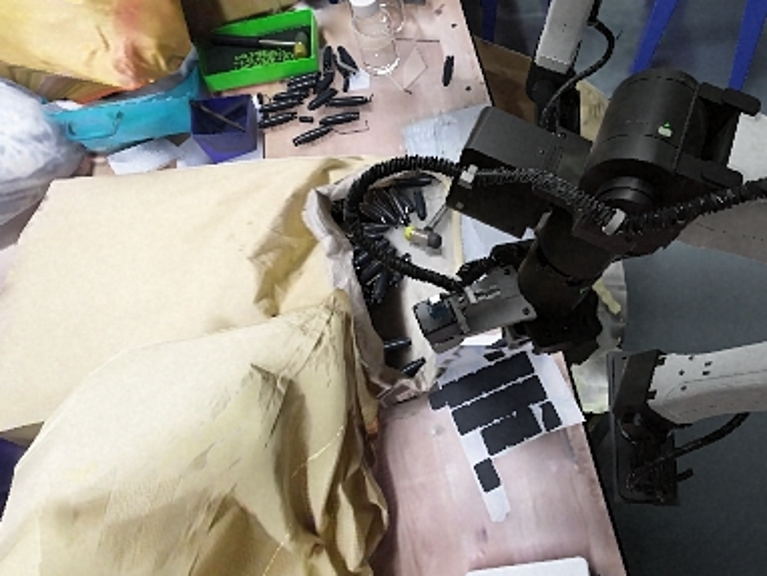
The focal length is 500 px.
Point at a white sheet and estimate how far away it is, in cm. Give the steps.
Pixel: (508, 390)
Endpoints: (461, 441), (567, 385)
Size in the image = √((567 - 461)² + (441 - 385)²) = 120 px
True size ≈ 16.6 cm
Distance from the camera = focal length × true size / size in the image = 500 × 16.6 / 120 = 69.2 cm
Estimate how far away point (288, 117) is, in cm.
94.9
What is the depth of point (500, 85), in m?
1.36
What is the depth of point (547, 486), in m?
0.66
